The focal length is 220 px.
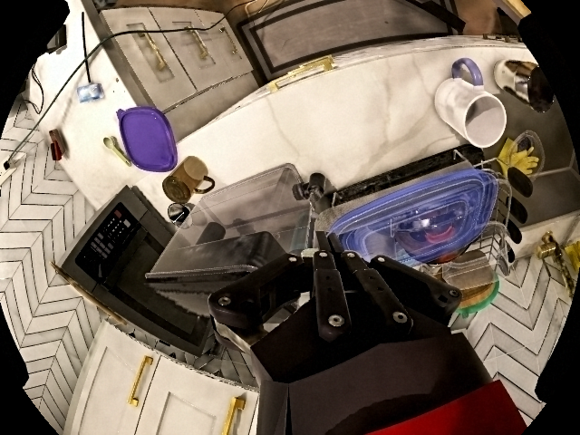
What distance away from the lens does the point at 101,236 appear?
1.345 ft

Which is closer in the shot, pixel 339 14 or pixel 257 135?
pixel 257 135

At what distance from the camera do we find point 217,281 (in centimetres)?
23.7

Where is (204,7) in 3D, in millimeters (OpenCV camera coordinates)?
(-386, -945, 604)

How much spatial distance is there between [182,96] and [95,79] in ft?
0.85

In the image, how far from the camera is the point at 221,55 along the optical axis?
694 mm

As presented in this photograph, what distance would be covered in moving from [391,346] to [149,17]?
832 millimetres

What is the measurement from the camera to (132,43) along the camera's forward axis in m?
0.33

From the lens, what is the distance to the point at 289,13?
2.554 feet

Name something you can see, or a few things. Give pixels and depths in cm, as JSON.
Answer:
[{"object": "white cup", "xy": [480, 114], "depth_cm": 22.3}, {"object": "purple lid", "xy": [150, 155], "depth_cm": 44.2}, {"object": "clear container", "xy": [226, 235], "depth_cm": 31.0}]

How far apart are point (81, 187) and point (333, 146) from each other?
98.9 cm

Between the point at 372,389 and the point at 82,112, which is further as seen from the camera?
the point at 82,112

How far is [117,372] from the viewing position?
0.40m

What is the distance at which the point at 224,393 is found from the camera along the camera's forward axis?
29.3cm

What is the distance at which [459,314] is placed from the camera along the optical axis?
1.508 ft

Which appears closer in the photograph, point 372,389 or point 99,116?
point 372,389

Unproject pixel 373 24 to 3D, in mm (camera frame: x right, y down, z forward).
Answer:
(425, -976, 744)

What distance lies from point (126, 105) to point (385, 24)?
1.18 metres
